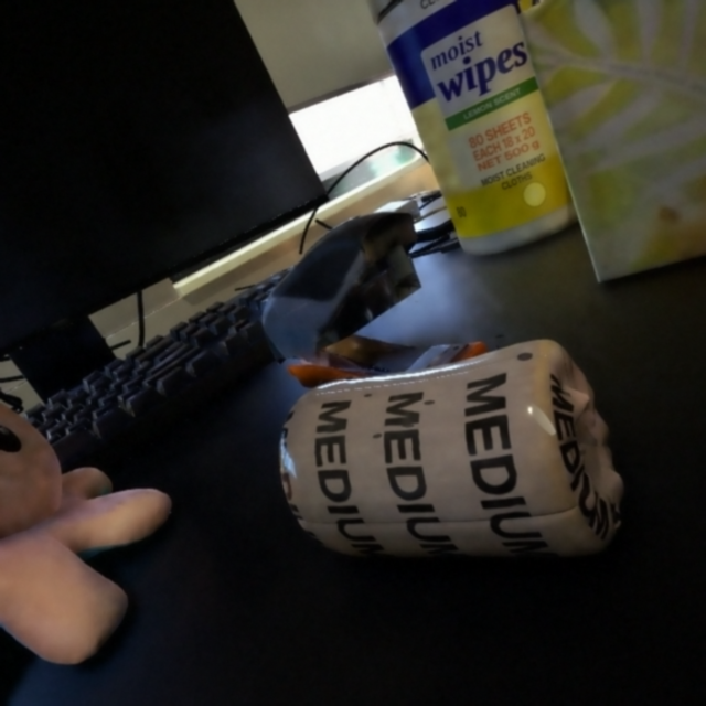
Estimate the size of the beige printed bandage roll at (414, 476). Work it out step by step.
Actual size ≈ 8.5 cm
Opposite edges: (288, 501), (608, 438)
Size in the image = sqrt((608 - 288)^2 + (501 - 438)^2) = 326 px
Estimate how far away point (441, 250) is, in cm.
47.8
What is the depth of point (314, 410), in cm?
14.5
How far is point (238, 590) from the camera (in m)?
0.171
